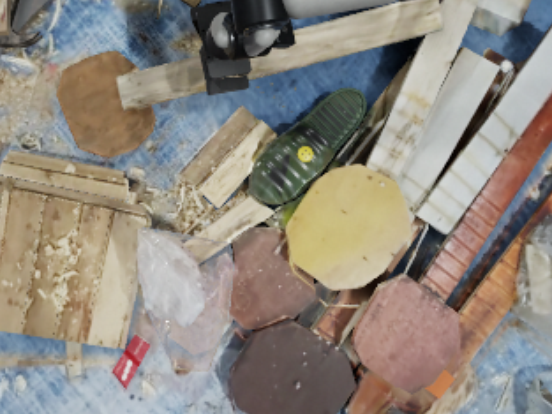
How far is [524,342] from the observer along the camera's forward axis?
1009 millimetres

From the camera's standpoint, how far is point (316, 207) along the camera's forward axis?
855 millimetres

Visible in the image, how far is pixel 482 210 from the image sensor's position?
2.989 feet

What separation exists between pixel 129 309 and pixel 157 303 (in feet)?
0.560

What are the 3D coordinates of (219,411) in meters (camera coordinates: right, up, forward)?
(-0.121, -0.394, 0.903)

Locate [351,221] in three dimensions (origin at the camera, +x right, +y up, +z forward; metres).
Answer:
(0.114, -0.026, 0.850)

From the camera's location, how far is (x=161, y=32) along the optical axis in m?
0.896

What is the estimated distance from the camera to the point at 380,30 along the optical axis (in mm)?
870

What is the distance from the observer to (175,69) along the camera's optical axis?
0.849m

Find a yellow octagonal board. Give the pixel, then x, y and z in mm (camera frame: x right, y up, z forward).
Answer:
[357,251], at (122, -76, 845)

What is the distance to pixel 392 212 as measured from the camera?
0.847 meters

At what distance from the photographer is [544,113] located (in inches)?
37.09
